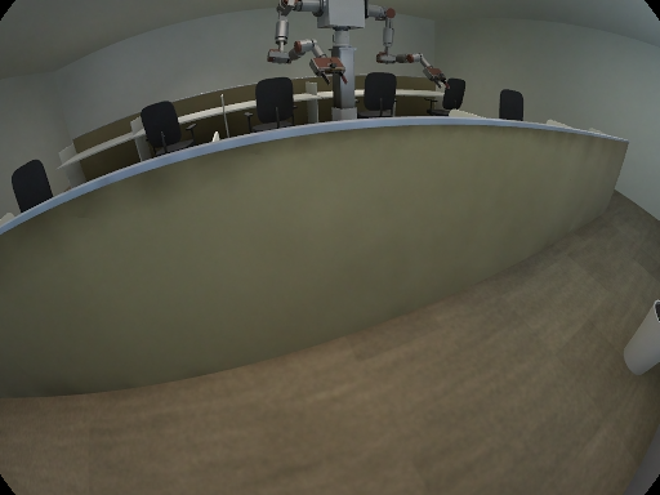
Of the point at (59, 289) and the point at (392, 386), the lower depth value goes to the point at (59, 289).
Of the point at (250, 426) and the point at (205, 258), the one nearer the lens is the point at (205, 258).
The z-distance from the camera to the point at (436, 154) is 91.6cm.
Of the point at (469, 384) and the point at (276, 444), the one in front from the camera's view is the point at (276, 444).
